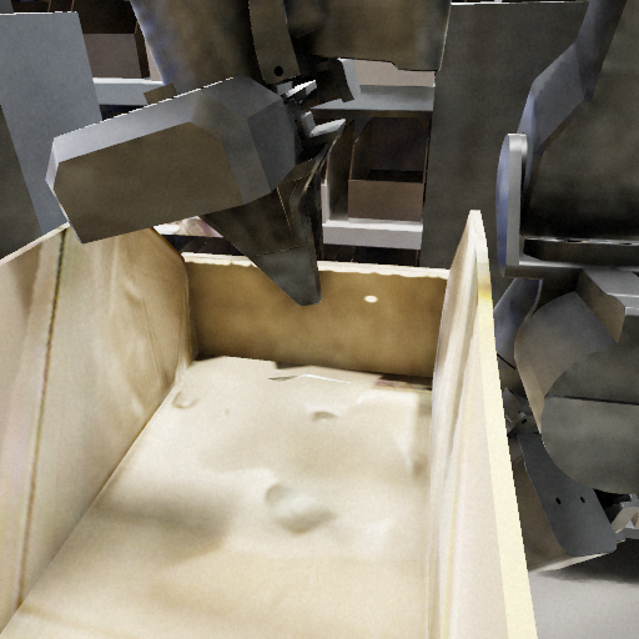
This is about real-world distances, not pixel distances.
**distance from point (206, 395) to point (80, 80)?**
Approximately 449 mm.

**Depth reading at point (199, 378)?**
Approximately 256 mm.

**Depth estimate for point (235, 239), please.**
Approximately 216 mm.

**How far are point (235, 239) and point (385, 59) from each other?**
Approximately 90 mm.

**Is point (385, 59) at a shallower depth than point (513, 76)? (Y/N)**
Y.

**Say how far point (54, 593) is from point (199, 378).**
Approximately 112 mm.

